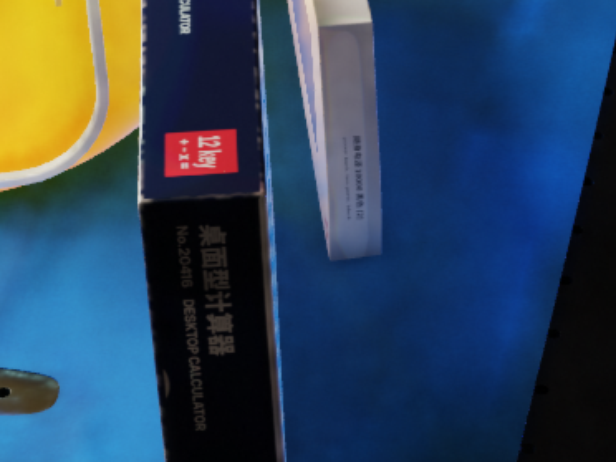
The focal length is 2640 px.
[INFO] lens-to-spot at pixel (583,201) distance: 38.2 inches
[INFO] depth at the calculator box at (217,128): 30.6 inches
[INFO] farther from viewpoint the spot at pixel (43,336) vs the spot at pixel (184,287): the spot at pixel (43,336)
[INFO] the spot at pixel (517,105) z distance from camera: 40.1 inches
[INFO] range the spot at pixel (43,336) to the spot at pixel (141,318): 1.4 inches
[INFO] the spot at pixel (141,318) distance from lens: 36.4 inches
